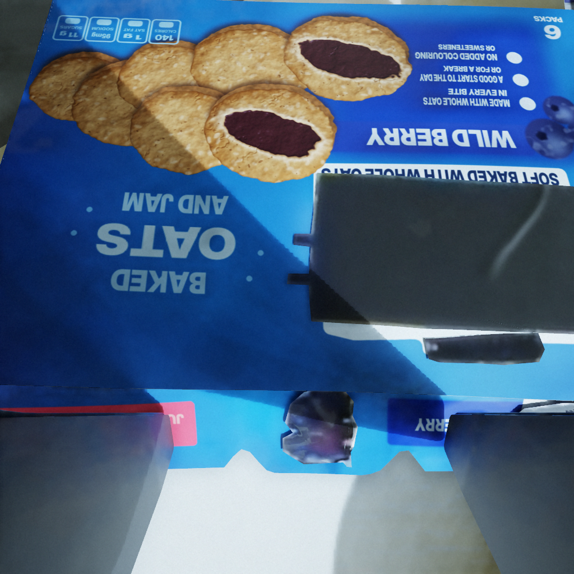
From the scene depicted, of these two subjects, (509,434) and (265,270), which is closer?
(509,434)

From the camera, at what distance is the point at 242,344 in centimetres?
11.6

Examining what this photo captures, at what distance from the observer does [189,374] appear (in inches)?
4.44

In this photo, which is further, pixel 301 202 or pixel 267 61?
pixel 267 61

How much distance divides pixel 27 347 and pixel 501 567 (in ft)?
0.388

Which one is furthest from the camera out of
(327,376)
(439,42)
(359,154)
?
(439,42)

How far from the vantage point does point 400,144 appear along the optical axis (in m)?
0.139

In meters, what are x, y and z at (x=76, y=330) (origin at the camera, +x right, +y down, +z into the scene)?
(-0.055, 0.011, 0.116)

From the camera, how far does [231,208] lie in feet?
0.427

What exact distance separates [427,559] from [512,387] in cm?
6.3

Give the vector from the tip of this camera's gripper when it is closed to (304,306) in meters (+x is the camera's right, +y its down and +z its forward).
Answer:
(-0.001, -0.032, 0.004)

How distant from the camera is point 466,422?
0.337ft

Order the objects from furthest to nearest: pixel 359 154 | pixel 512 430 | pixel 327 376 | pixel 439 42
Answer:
1. pixel 439 42
2. pixel 359 154
3. pixel 327 376
4. pixel 512 430

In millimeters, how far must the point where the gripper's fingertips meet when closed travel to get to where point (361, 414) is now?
14

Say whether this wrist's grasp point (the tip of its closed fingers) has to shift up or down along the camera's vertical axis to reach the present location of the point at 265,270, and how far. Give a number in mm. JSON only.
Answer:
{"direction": "up", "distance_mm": 42}

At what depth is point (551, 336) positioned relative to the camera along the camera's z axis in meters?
0.117

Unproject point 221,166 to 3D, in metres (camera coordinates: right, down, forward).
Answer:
(-0.020, -0.037, 0.136)

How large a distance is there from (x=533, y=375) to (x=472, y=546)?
2.43 inches

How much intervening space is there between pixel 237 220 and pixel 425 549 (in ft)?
0.376

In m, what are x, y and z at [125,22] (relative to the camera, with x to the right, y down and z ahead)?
(-0.058, -0.096, 0.161)

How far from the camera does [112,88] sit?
14.8 cm

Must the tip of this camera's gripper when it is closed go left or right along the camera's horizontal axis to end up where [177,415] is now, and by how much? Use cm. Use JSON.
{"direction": "left", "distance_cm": 3.5}

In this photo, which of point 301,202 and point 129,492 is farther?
point 301,202

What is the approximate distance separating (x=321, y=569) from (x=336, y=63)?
0.537ft

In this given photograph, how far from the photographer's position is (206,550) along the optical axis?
0.440ft

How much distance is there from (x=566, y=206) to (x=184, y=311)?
0.115 metres

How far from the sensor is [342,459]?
0.391 feet
